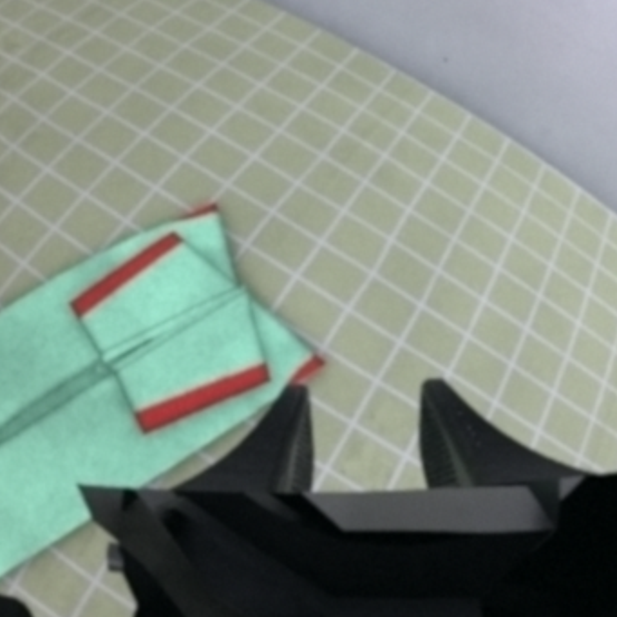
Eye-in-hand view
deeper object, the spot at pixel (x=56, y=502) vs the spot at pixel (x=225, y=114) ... the spot at pixel (x=225, y=114)
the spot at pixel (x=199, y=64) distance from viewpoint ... 49.9 cm
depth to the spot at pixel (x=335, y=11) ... 51.7 cm
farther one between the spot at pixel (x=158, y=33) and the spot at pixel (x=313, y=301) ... the spot at pixel (x=158, y=33)
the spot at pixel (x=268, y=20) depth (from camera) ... 54.1 cm
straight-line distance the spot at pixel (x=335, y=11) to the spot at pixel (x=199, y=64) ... 15.3 cm
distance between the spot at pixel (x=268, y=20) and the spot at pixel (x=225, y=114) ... 15.2 cm
